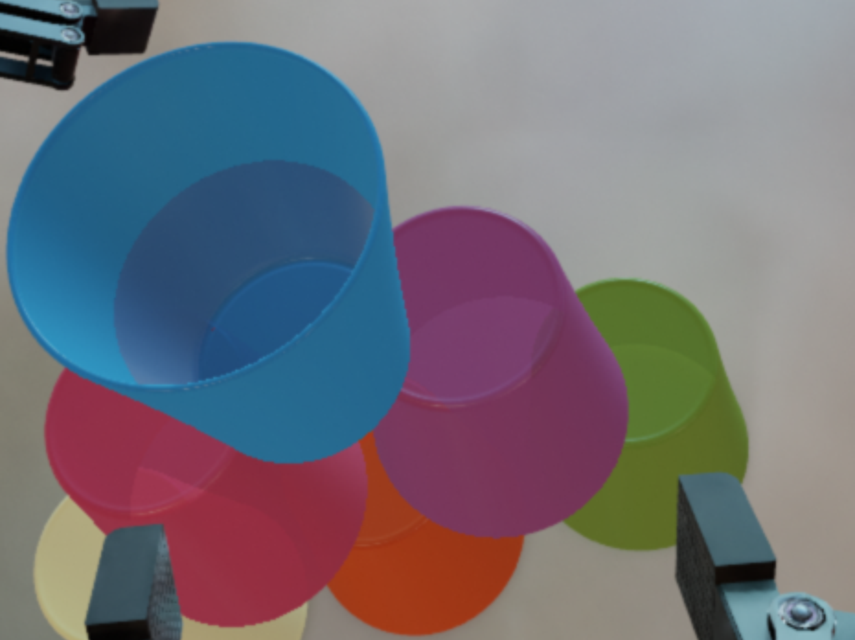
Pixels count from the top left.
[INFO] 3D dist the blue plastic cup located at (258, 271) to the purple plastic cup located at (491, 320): 6.3 cm
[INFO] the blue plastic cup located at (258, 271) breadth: 8.7 cm
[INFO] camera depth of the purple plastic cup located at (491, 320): 30.6 cm
